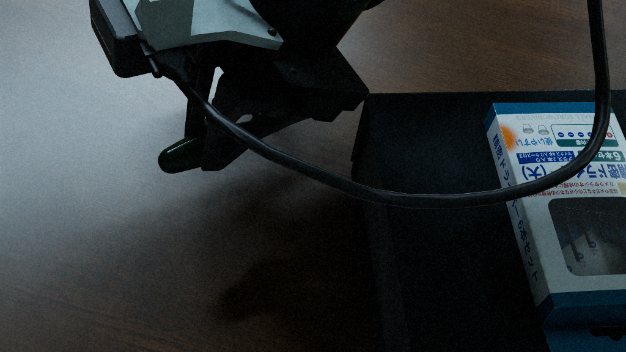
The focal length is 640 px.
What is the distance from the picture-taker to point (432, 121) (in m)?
0.403

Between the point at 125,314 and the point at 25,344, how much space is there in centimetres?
6.0

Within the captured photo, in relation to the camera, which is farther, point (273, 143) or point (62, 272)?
point (273, 143)

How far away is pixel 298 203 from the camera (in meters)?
0.463

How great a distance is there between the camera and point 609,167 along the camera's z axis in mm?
368

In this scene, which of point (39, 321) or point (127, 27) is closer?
point (127, 27)

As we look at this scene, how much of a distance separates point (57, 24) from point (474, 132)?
1.201 ft

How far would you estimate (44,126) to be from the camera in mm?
483

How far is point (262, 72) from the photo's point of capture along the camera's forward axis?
0.320 meters

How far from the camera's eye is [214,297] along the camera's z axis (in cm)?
41.7

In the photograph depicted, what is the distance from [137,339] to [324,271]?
12.8 centimetres

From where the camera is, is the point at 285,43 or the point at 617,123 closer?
the point at 285,43

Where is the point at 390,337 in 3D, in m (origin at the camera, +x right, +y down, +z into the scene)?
(0.047, 0.098, 0.386)

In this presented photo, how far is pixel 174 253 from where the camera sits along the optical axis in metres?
0.432

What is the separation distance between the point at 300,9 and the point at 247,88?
0.047m

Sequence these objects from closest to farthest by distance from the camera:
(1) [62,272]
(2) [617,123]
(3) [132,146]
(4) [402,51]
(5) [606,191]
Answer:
(5) [606,191] < (2) [617,123] < (1) [62,272] < (3) [132,146] < (4) [402,51]

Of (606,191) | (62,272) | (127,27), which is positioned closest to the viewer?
(127,27)

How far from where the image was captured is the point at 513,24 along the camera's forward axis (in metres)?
0.592

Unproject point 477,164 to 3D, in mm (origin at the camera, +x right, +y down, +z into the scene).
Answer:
(100, -7, 388)

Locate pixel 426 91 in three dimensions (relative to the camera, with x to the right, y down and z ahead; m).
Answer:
(0.095, -0.071, 0.536)

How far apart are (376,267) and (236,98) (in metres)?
0.163

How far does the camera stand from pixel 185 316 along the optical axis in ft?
1.339

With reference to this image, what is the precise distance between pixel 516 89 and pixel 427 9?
0.117 m
